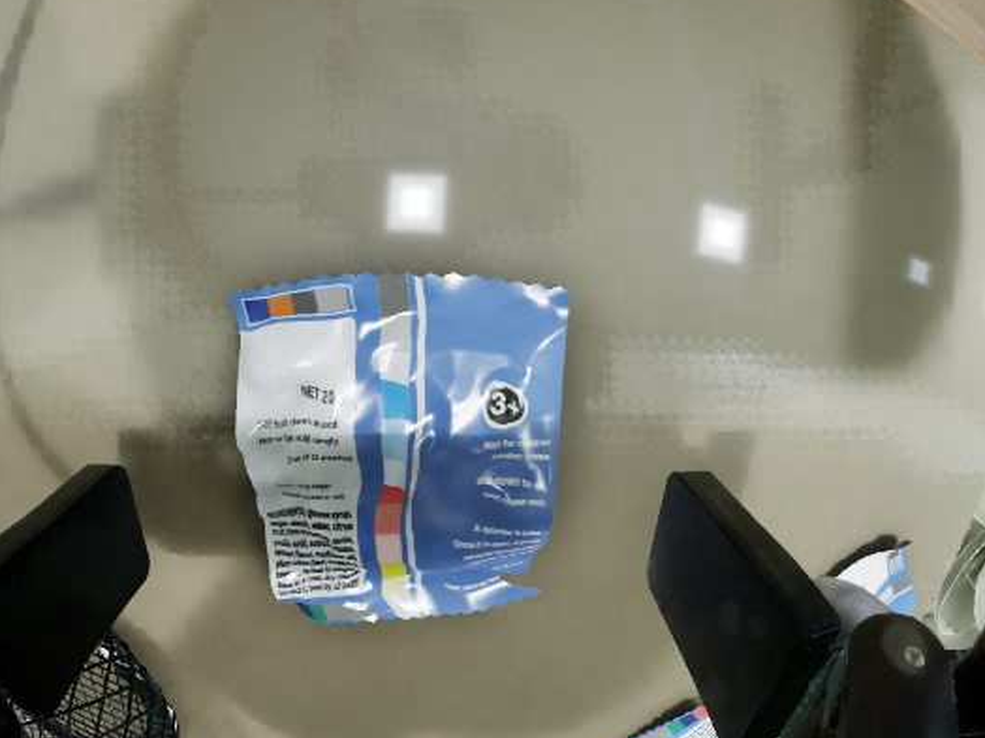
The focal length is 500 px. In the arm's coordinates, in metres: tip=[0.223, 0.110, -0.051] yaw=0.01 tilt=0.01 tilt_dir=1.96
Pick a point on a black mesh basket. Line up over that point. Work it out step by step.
Black mesh basket: at (138, 675)
Going straight down, the gripper lands at: (396, 459)
Error right in the image ~ -0.099 m
Error up in the image ~ -0.089 m
Image right, in the arm's axes = (cos(yaw), sin(yaw)) = (cos(0.01), sin(0.01)) = (1.000, 0.010)
Image up, in the arm's axes = (-sin(yaw), cos(yaw)) = (-0.010, 1.000)
Move = error right * image right + error up * image up = -0.099 * (1.000, 0.010) + (-0.089) * (-0.010, 1.000) = (-0.098, -0.090) m
New position = tip + move = (0.223, 0.110) + (-0.098, -0.090) = (0.125, 0.020) m
Length of the move = sqrt((-0.098)**2 + (-0.090)**2) = 0.133 m
Lined up before the move (within 0.02 m)? 0.133 >= 0.02, so no
